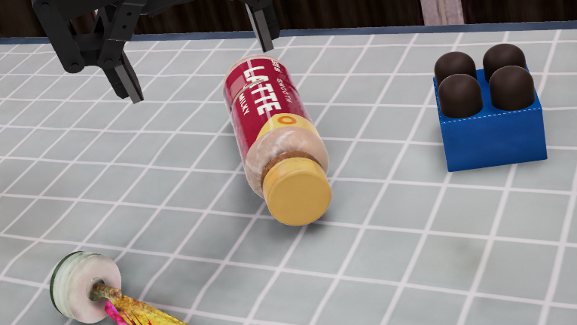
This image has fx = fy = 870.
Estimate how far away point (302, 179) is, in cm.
52.9
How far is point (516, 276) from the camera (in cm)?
46.9
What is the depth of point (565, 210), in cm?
50.5
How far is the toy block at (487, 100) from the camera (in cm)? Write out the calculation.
Physical size ≈ 6.9 cm
Opposite edges: (482, 63), (498, 165)
Size in the image = √((498 − 482)² + (165 − 63)²) = 103 px
Depth = focal length × physical size / size in the image = 870 × 6.9 / 103 = 58.3 cm
